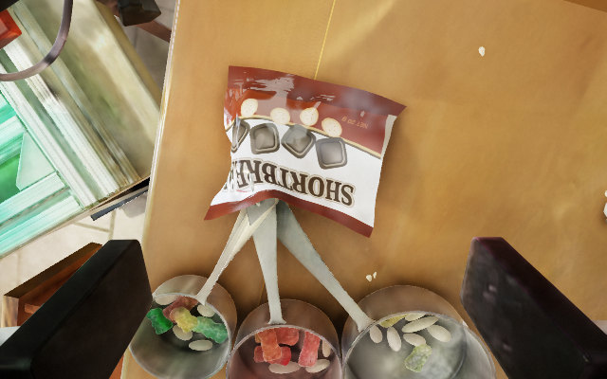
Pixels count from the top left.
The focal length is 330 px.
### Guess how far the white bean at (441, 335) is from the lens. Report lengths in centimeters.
The depth is 21cm.

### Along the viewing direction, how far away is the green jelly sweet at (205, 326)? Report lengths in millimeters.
Approximately 214mm.

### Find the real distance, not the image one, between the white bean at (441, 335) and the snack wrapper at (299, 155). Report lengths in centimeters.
15cm or so.

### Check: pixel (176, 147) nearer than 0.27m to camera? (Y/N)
Y

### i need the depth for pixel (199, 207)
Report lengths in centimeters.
Pixel (199, 207) sits about 21cm away.

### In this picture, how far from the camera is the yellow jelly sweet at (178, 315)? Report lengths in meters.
Approximately 0.21m.

